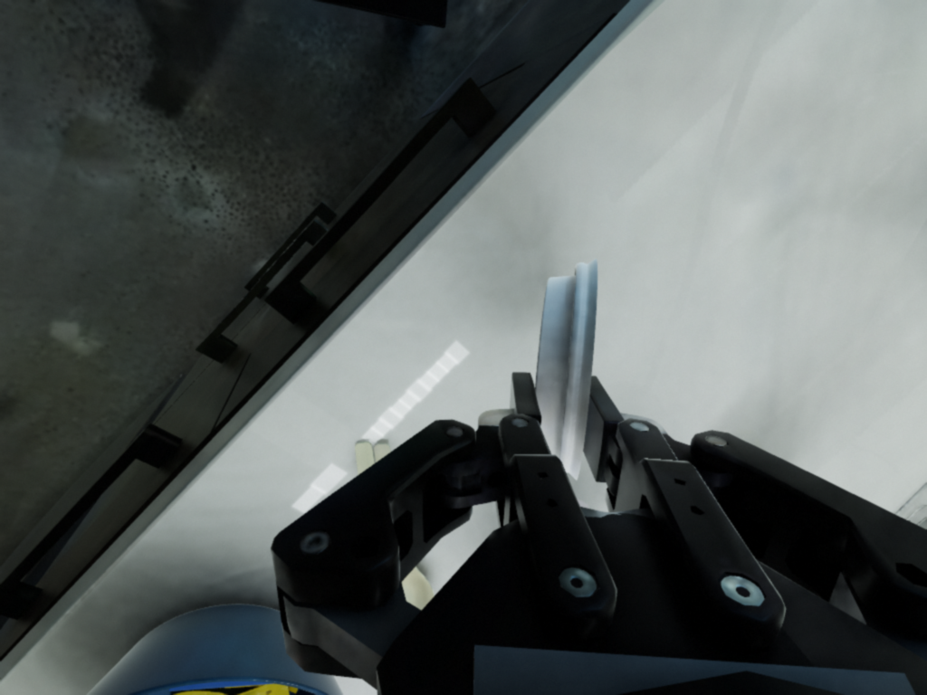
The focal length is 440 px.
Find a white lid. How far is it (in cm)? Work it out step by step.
Pixel: (563, 399)
Opposite edges: (537, 365), (592, 370)
Span in pixels = √((592 - 537)² + (370 - 365)²) = 55 px
Real span ≈ 2.0 cm
Depth = focal length · real span / span in pixels = 440 · 2.0 / 55 = 16.0 cm
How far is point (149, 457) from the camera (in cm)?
35.1
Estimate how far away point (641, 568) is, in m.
0.080
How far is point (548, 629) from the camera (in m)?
0.068
